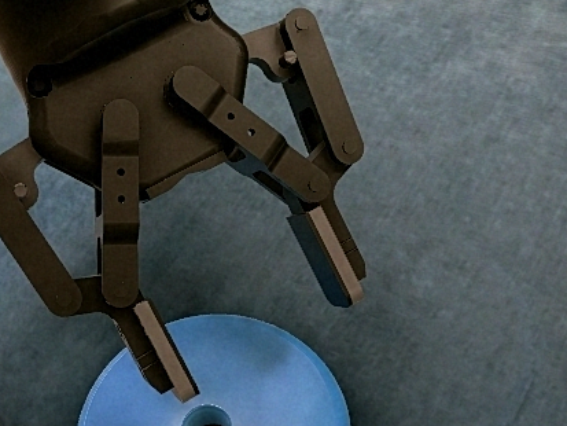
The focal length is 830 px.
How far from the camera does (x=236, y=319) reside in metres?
0.355

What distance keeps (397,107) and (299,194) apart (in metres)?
0.175

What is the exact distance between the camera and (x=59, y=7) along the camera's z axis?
252mm

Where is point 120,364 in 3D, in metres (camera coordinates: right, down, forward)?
(-0.068, 0.063, 0.343)

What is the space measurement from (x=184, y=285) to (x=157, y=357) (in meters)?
0.105

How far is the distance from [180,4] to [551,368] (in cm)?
20.3

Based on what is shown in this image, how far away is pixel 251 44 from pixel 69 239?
16.5 cm

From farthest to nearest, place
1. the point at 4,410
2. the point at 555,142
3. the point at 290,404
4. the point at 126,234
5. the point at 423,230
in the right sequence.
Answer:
the point at 555,142 → the point at 423,230 → the point at 4,410 → the point at 290,404 → the point at 126,234

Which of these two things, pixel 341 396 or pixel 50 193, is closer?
pixel 341 396

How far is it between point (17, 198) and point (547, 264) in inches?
9.11

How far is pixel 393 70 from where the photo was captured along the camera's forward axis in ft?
1.559

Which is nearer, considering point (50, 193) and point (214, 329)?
point (214, 329)

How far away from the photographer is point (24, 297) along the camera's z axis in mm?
389

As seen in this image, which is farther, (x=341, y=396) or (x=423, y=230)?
(x=423, y=230)

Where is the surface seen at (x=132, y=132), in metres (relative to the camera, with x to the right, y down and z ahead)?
(-0.050, -0.027, 0.271)

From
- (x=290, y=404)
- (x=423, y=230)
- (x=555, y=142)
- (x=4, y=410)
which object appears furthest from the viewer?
(x=555, y=142)

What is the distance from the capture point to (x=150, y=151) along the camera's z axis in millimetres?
281

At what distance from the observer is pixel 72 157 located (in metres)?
0.273

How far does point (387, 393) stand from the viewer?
341 millimetres

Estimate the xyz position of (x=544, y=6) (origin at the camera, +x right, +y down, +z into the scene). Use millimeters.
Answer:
(151, -121, 501)

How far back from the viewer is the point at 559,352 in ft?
1.139

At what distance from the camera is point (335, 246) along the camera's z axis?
299 mm

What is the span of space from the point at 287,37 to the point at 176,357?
12.0cm
